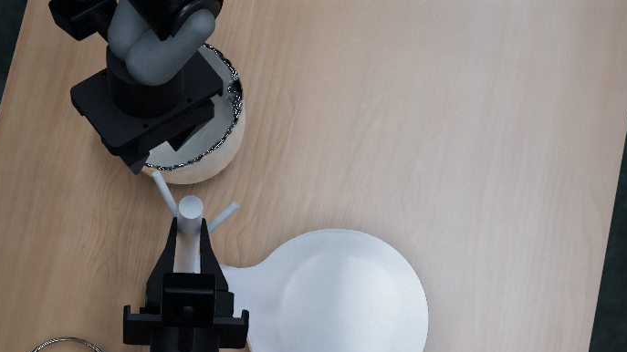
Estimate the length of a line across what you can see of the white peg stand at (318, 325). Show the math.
Real size ≈ 17.3 cm
Edge pixels: (250, 350), (423, 288)
Size in the image = √((423 − 250)² + (350 − 288)²) = 184 px
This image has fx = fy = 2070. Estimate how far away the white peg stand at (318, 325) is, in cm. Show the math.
Distance from the camera = focal length × real size / size in the image = 2070 × 17.3 / 184 = 194.6 cm
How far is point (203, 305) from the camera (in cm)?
160.7
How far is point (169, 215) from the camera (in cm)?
197.4
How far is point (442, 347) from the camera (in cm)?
195.7
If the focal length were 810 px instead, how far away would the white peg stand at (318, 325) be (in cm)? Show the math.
Distance from the camera = focal length × real size / size in the image = 810 × 17.3 / 184 = 76.2 cm
